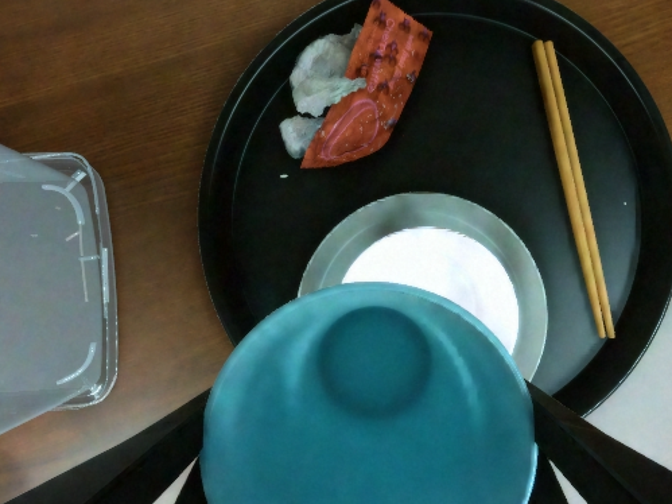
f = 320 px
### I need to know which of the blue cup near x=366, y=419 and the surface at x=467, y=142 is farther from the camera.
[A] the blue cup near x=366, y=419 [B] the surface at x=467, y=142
[B]

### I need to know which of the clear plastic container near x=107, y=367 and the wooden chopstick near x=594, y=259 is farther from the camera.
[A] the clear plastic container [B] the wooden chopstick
[A]

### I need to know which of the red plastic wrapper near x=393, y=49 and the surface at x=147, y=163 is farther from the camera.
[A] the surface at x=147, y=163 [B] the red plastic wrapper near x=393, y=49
[A]

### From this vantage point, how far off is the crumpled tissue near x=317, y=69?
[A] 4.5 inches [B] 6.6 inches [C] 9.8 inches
[C]

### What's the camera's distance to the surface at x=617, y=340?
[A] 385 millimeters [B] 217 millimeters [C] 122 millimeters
[B]

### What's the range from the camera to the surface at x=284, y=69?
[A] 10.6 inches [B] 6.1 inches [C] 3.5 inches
[A]

